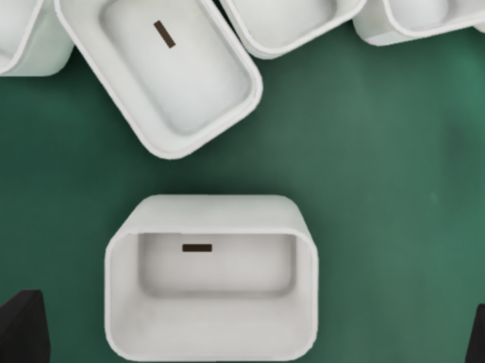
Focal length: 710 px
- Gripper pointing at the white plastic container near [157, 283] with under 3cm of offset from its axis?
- No
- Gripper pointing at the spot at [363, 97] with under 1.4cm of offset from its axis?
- No
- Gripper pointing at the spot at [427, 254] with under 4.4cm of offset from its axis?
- No
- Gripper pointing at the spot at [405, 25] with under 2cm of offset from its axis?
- No
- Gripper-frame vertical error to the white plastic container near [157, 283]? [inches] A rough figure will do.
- 2in down
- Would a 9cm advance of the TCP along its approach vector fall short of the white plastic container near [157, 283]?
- No
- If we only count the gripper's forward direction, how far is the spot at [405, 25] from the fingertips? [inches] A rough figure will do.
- 4in
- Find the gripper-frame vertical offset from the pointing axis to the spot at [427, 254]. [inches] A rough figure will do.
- 2in down
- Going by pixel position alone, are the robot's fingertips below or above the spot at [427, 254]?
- Below
